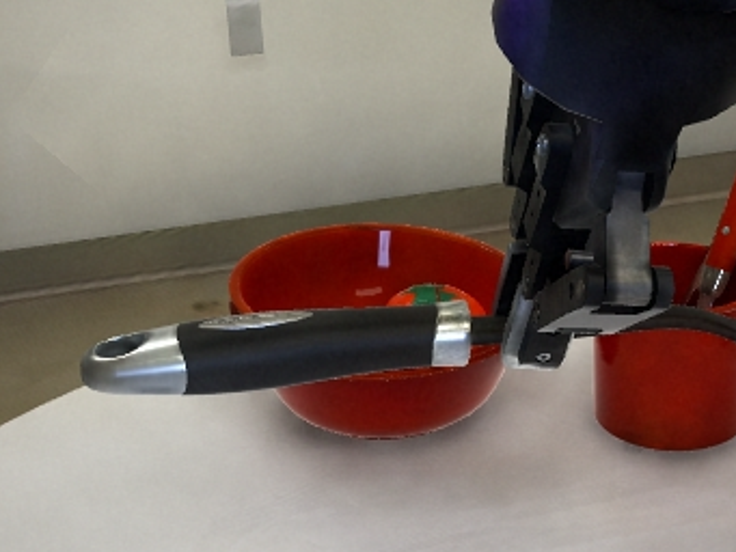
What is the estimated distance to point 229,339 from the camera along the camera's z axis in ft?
1.613

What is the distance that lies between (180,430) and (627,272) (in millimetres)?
438

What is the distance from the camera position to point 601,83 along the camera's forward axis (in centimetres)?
38.6

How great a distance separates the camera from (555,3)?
0.380 meters

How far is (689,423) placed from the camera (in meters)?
0.742

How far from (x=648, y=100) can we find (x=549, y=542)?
1.121 ft

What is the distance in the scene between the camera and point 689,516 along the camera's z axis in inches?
27.52

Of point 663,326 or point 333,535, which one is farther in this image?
point 333,535

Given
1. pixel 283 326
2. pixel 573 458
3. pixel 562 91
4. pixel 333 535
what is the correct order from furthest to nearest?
pixel 573 458 → pixel 333 535 → pixel 283 326 → pixel 562 91

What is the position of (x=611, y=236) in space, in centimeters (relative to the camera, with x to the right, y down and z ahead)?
(6.6, -1.1, 40.7)

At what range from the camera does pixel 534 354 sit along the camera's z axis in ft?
1.603

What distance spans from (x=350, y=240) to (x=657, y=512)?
251mm

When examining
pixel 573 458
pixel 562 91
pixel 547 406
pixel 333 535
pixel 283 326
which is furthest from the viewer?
pixel 547 406

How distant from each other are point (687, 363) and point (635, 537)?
0.312 feet

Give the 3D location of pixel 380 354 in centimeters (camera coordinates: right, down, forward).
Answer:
(0.4, 2.6, 49.5)

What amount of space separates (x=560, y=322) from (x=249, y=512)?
323 mm

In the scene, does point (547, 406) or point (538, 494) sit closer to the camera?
point (538, 494)

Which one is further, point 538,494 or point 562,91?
point 538,494

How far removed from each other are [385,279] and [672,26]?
0.500 metres

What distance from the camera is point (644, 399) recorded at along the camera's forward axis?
743mm

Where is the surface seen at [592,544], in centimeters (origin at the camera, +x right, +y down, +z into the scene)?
(10.3, 12.3, 68.2)

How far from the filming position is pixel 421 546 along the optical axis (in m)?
0.687

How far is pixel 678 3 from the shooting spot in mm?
365
